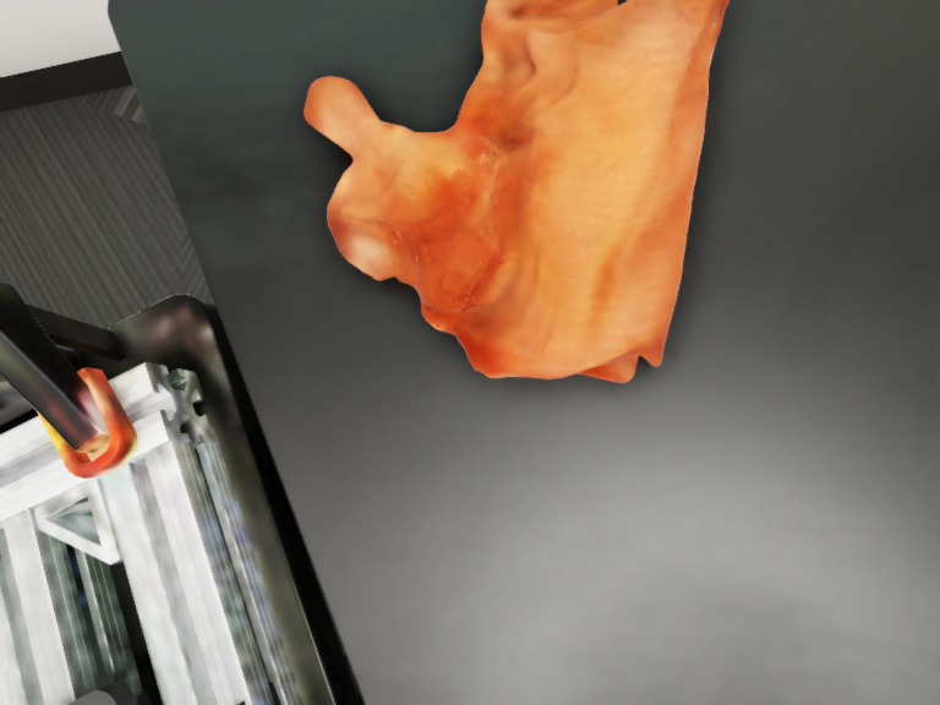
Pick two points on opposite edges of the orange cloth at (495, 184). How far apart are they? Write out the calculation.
Physical size ~ 13.9 cm
Edge pixels: (340, 178), (692, 192)
Size in the image = sqrt((692 - 340)**2 + (192 - 178)**2) = 352 px
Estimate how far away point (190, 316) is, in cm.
32.6
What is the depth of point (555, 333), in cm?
22.5
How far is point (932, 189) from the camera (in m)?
0.237
